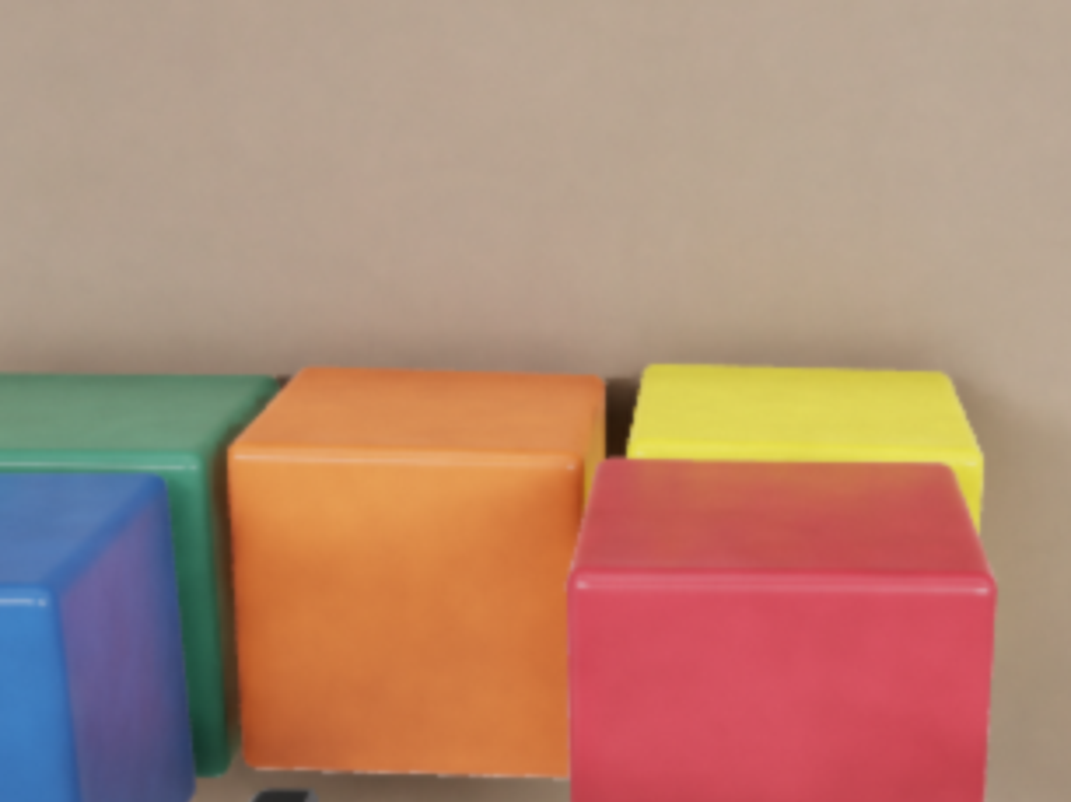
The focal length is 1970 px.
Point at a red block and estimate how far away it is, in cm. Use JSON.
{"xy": [733, 709], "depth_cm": 23.0}
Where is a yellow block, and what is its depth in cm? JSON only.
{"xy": [810, 418], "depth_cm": 28.7}
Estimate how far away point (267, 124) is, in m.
0.309
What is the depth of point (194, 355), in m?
0.320
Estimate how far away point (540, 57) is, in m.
0.305
